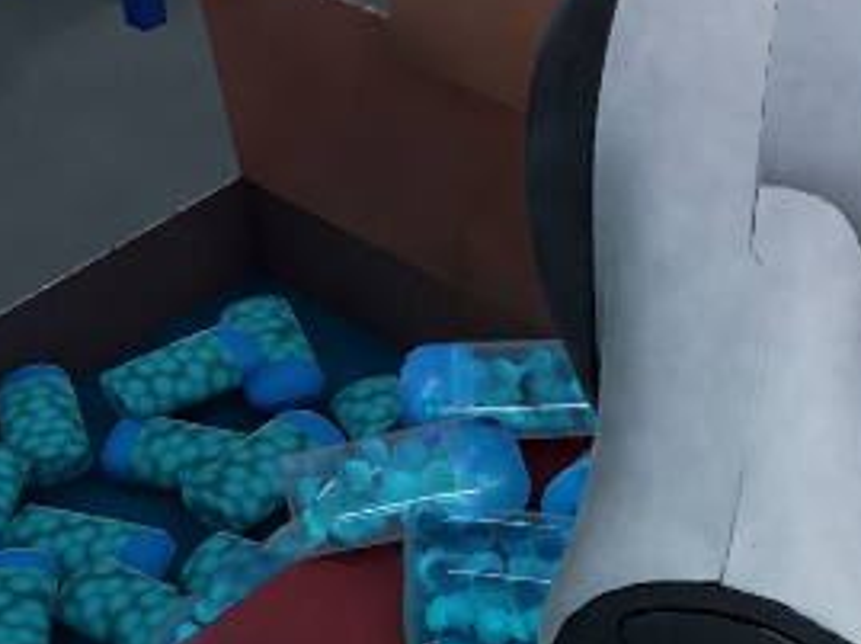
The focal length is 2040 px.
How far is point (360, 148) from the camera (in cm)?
90.3
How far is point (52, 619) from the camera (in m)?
0.84
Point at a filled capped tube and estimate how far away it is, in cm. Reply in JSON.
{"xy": [344, 482], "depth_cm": 58.5}
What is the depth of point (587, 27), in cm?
33.5
